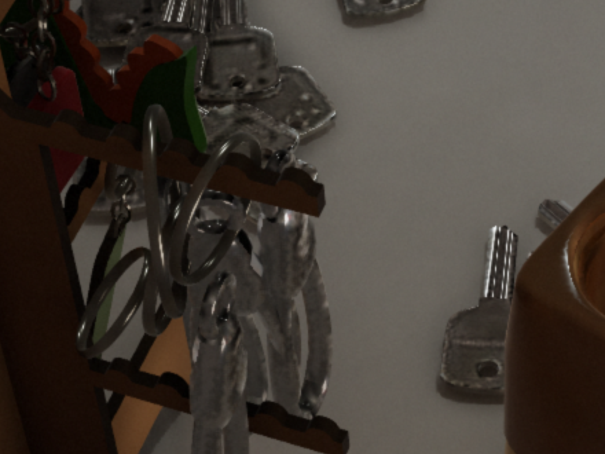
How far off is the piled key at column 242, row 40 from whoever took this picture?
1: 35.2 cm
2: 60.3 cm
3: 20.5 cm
2
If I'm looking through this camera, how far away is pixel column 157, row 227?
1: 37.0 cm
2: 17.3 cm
1
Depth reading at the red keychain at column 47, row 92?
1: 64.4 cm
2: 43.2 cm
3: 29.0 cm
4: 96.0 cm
2
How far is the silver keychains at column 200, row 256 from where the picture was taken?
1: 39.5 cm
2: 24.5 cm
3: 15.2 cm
1
